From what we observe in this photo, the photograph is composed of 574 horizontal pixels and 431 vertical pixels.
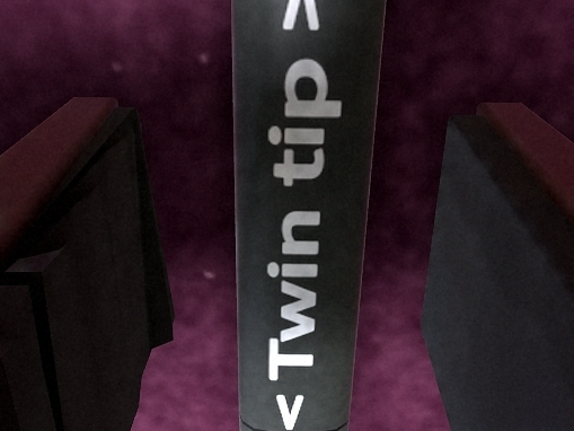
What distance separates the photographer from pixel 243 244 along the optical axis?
0.245ft

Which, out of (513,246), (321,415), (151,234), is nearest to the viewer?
(513,246)

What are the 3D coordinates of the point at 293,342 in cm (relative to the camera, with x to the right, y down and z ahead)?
(0.1, 1.6, 7.9)

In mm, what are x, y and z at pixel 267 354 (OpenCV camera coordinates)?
(-2, 17, 80)

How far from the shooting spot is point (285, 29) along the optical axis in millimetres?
62

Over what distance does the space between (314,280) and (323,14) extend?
3.0 centimetres

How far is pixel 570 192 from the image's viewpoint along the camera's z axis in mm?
43

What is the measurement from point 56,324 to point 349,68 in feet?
0.13

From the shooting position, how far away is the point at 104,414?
4.9 centimetres

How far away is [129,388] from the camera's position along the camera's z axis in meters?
0.06

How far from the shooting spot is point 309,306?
77mm

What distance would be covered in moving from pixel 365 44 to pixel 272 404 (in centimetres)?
4.7

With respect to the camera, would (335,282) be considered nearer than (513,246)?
No

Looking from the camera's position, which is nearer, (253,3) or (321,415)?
(253,3)

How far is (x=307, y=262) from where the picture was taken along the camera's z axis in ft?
0.24

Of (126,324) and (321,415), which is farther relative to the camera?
(321,415)

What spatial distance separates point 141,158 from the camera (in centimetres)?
6.1

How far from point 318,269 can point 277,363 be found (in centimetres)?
1.5

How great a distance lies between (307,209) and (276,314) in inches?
0.57

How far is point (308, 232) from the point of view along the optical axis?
0.236 ft

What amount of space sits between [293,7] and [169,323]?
35 mm

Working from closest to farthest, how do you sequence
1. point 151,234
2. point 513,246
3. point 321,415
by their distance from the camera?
point 513,246 → point 151,234 → point 321,415

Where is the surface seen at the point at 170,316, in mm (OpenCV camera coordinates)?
(-13, 11, 70)
